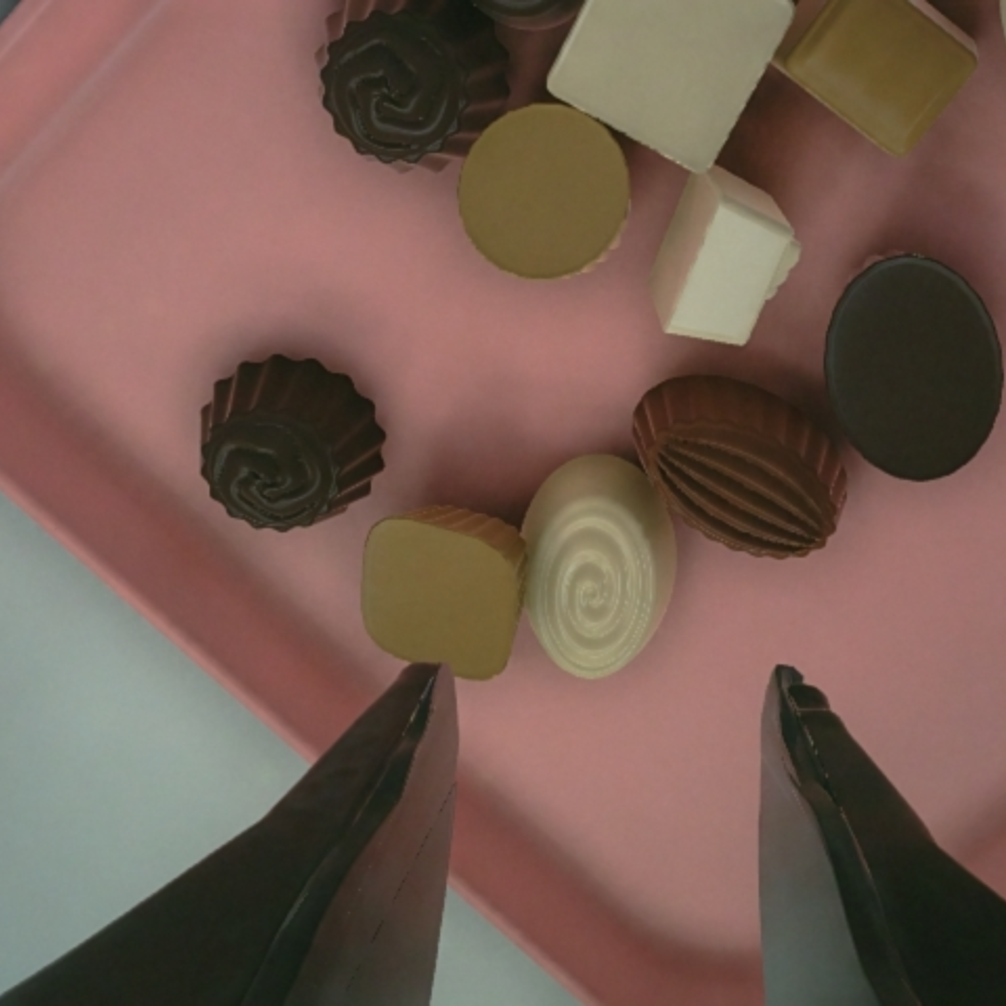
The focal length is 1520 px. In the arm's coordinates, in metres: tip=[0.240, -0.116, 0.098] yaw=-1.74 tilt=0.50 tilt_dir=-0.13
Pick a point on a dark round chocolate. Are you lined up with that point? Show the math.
Dark round chocolate: at (292, 476)
Going straight down, the gripper lands at: (662, 301)
Error right in the picture ~ -0.058 m
Error up in the picture ~ -0.024 m
Picture right, in the arm's axes = (cos(yaw), sin(yaw)) = (cos(-1.74), sin(-1.74)) = (-0.168, -0.986)
Picture up, in the arm's axes = (-sin(yaw), cos(yaw)) = (0.986, -0.168)
Move = error right * picture right + error up * picture up = -0.058 * (-0.168, -0.986) + (-0.024) * (0.986, -0.168) = (-0.014, 0.061) m
Goal = tip + move = (0.240, -0.116) + (-0.014, 0.061) = (0.226, -0.055) m
Length of the move = sqrt((-0.014)**2 + 0.061**2) = 0.063 m
Lined up (within 0.02 m)? 0.063 >= 0.02, so no
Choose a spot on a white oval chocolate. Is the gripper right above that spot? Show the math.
White oval chocolate: at (629, 566)
Going straight down, the gripper lands at: (662, 301)
Error right in the picture ~ -0.004 m
Error up in the picture ~ -0.041 m
Picture right, in the arm's axes = (cos(yaw), sin(yaw)) = (cos(-1.74), sin(-1.74)) = (-0.168, -0.986)
Picture up, in the arm's axes = (-sin(yaw), cos(yaw)) = (0.986, -0.168)
Move = error right * picture right + error up * picture up = -0.004 * (-0.168, -0.986) + (-0.041) * (0.986, -0.168) = (-0.040, 0.011) m
Goal = tip + move = (0.240, -0.116) + (-0.040, 0.011) = (0.200, -0.105) m
Length of the move = sqrt((-0.040)**2 + 0.011**2) = 0.041 m
Lined up (within 0.02 m)? 0.041 >= 0.02, so no
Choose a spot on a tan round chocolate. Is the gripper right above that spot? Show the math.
Tan round chocolate: at (520, 189)
Going straight down, the gripper lands at: (662, 301)
Error right in the picture ~ -0.021 m
Error up in the picture ~ 0.022 m
Picture right, in the arm's axes = (cos(yaw), sin(yaw)) = (cos(-1.74), sin(-1.74)) = (-0.168, -0.986)
Picture up, in the arm's axes = (-sin(yaw), cos(yaw)) = (0.986, -0.168)
Move = error right * picture right + error up * picture up = -0.021 * (-0.168, -0.986) + 0.022 * (0.986, -0.168) = (0.025, 0.017) m
Goal = tip + move = (0.240, -0.116) + (0.025, 0.017) = (0.265, -0.099) m
Length of the move = sqrt(0.025**2 + 0.017**2) = 0.030 m
Lined up (within 0.02 m)? 0.030 >= 0.02, so no
